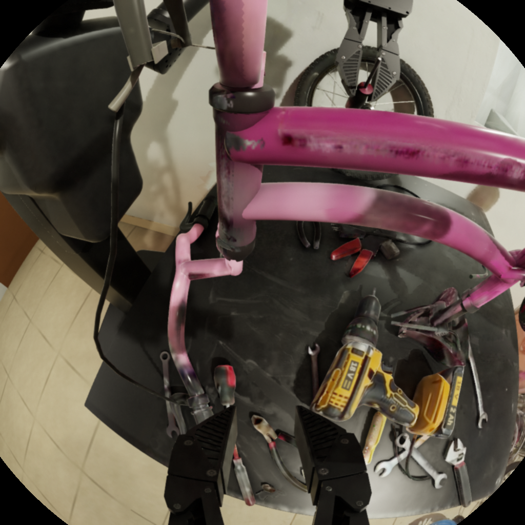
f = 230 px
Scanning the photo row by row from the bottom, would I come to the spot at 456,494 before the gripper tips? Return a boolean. True.
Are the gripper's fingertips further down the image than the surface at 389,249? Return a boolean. True.
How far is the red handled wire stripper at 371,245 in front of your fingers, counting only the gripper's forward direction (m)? Close to 0.267 m.
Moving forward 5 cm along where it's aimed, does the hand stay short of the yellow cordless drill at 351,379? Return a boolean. True
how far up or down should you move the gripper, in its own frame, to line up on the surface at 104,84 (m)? The gripper should go 0.360 m up.
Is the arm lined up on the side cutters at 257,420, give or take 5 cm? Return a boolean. False
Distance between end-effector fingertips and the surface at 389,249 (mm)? 405 mm away.
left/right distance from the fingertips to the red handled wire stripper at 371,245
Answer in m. Around 0.220 m to the right.
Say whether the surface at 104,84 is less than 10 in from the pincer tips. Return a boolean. False
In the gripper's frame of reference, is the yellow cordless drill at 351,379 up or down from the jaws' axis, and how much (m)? It's 0.023 m down.
